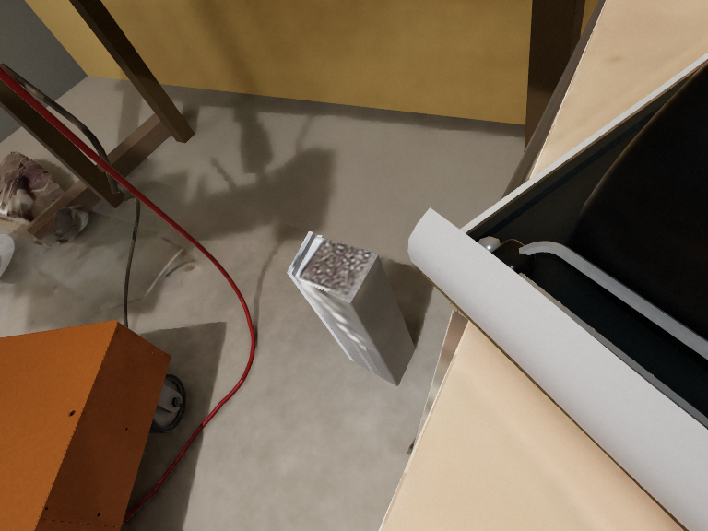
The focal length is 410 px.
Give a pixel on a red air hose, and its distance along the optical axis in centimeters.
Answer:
[112, 173], 62.9 centimeters

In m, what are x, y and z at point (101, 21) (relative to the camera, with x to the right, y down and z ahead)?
(-0.839, -0.812, 1.349)

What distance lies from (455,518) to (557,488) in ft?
0.07

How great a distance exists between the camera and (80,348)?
722mm

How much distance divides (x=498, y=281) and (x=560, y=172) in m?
0.04

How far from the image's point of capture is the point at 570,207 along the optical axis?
99mm

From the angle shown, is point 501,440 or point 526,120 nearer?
point 501,440

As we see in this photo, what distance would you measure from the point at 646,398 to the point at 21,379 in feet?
3.05

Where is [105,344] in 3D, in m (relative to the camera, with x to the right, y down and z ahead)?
(-0.435, 0.138, 0.710)

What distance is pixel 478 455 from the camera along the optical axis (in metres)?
0.09

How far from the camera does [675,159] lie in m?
0.06

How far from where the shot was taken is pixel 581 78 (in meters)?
0.15

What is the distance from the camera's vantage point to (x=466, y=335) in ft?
0.34

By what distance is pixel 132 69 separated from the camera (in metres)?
1.47

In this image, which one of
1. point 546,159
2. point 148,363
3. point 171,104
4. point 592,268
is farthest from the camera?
point 171,104

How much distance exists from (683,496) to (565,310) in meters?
0.03

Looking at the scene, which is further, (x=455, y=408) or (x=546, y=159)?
(x=546, y=159)

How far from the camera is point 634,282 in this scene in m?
0.07
